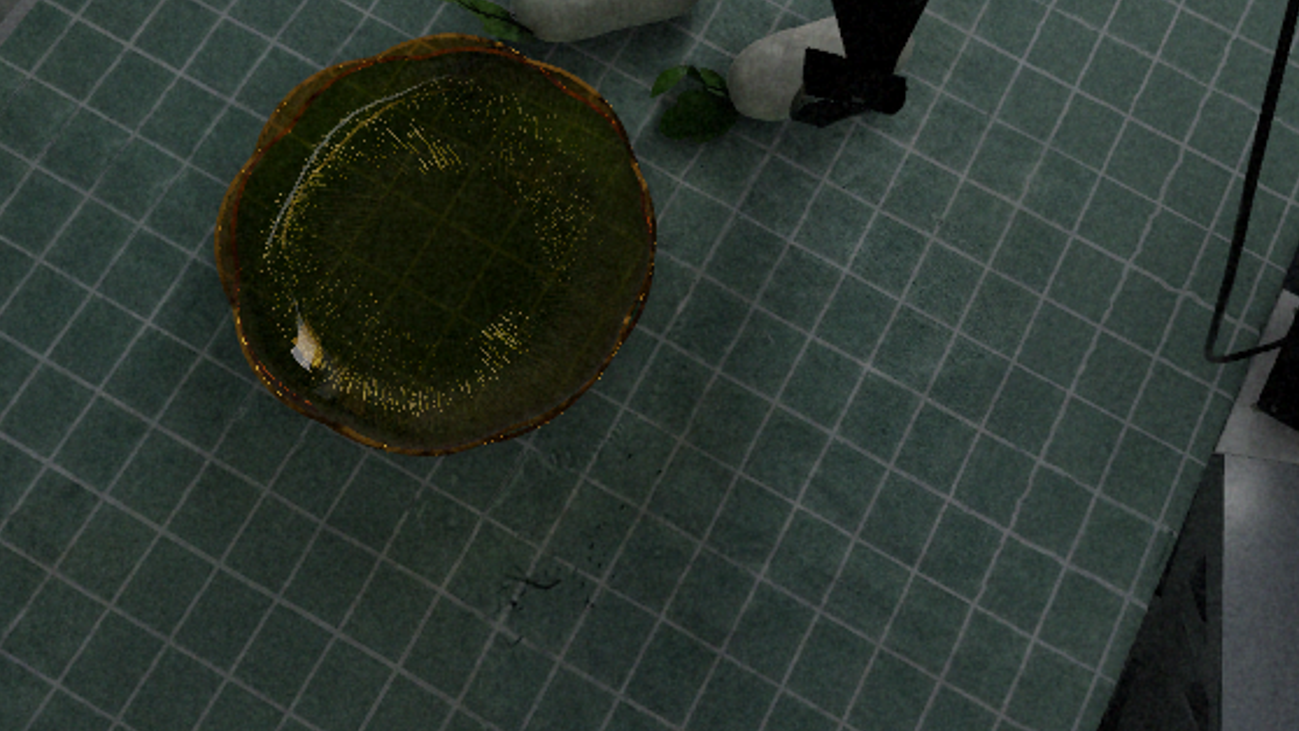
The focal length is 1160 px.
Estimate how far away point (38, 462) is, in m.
0.671
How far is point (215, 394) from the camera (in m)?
0.687
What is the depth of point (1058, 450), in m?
0.708
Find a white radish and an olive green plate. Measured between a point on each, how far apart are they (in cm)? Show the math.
White radish: pixel (762, 96), depth ≈ 71.9 cm
Olive green plate: pixel (389, 313), depth ≈ 68.9 cm
Offset across the image ≈ 25.9 cm
Depth offset = 71.9 - 68.9 = 3.0 cm
Total distance = √(offset across the image² + depth offset²) = √(25.9² + 3.0²) = 26.1 cm
